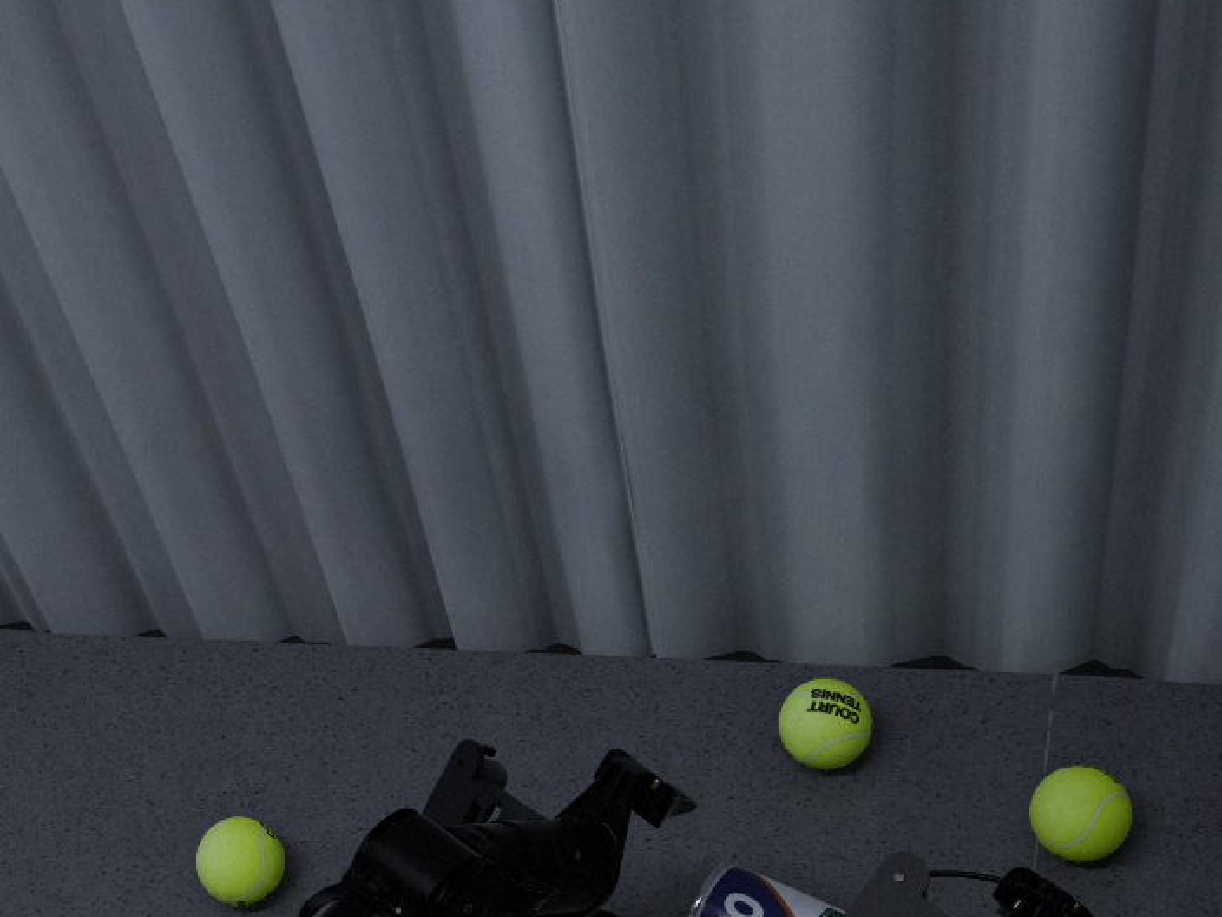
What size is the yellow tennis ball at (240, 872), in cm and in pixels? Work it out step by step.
True size: about 6.6 cm
Opposite edges: (240, 816), (240, 904)
Size in pixels = 904 - 816 = 88 px
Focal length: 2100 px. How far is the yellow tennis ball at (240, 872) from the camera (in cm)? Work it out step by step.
Depth = focal length * true size / size in pixels = 2100 * 6.6 / 88 = 157.5 cm
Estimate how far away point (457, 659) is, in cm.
170.8
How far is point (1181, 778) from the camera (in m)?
1.498
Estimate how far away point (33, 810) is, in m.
1.709
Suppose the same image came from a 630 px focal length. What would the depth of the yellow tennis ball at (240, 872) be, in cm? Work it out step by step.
Depth = focal length * true size / size in pixels = 630 * 6.6 / 88 = 47.2 cm
